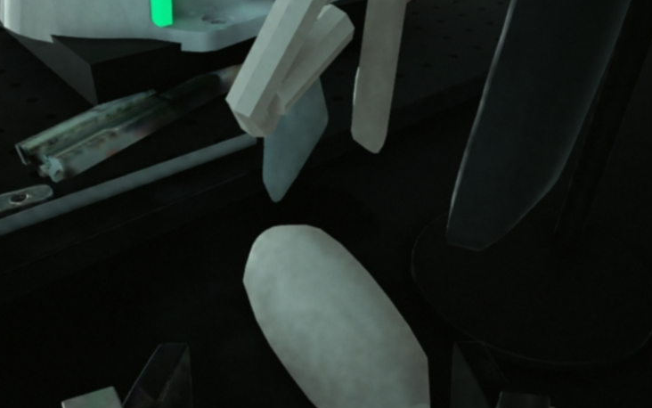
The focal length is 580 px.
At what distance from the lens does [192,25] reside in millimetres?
286

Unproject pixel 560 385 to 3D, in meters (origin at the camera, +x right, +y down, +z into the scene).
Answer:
(0.075, 0.058, 0.187)

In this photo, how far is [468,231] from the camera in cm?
12.0

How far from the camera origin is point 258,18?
30.1cm

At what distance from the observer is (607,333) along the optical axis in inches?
7.80

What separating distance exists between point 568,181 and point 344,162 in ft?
0.360

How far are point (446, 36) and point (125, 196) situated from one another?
25.9 cm

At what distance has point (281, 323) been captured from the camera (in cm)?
17.0

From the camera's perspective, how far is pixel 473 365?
5.25 inches

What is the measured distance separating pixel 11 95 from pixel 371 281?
0.236 m

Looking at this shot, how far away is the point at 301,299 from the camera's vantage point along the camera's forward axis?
16.8 centimetres

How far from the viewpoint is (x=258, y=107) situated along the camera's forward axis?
0.118 meters

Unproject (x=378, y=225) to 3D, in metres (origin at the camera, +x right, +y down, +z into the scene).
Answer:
(0.023, 0.010, 0.255)

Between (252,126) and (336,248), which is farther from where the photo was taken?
(336,248)

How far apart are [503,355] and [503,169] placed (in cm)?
9.8

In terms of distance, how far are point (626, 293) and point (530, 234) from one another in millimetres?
42

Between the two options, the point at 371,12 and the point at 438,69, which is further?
the point at 438,69

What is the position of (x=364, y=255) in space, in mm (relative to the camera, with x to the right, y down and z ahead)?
(16, 21, 239)

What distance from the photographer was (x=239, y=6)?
31.3 cm

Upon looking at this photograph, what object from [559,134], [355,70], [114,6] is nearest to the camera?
[559,134]

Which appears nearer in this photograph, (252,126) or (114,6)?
(252,126)

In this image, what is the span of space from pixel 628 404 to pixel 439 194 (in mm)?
121

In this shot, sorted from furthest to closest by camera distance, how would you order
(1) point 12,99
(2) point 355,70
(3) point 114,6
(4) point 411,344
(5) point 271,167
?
(2) point 355,70
(1) point 12,99
(3) point 114,6
(5) point 271,167
(4) point 411,344
